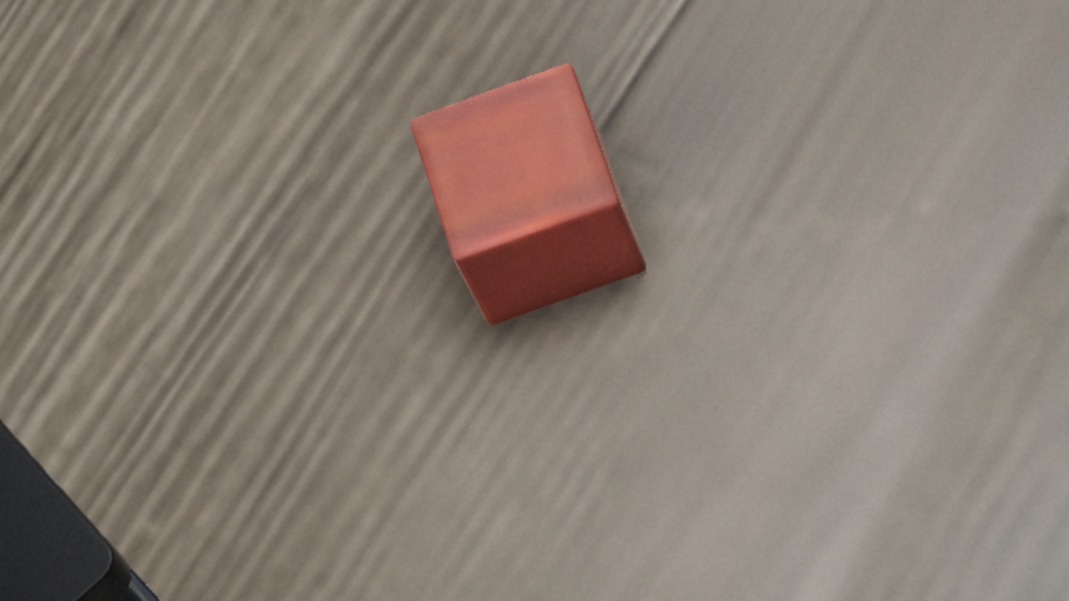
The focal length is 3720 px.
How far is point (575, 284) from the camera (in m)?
0.648
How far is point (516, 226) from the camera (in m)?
0.626
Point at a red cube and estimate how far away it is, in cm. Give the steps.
Location: (516, 199)
Edge pixels: (489, 91), (564, 300)
Span in the image = √((564 − 489)² + (300 − 91)²) = 222 px
Real span ≈ 4.0 cm
Depth = focal length × real span ÷ span in the image = 3720 × 4.0 ÷ 222 = 67.0 cm
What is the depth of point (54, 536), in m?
0.388
